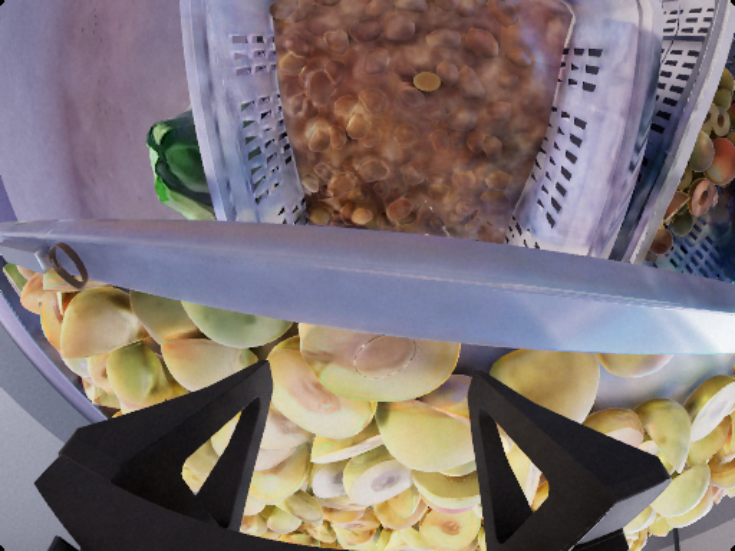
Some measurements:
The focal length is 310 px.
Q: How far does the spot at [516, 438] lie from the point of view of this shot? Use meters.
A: Approx. 0.07 m.
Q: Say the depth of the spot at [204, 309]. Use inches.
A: Approx. 5 in.
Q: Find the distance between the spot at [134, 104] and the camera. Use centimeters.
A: Approx. 47 cm.
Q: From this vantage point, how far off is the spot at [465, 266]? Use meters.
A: Approx. 0.07 m.
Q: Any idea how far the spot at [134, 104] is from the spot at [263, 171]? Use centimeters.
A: Approx. 49 cm.
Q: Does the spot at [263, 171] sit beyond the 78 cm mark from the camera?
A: Nope.
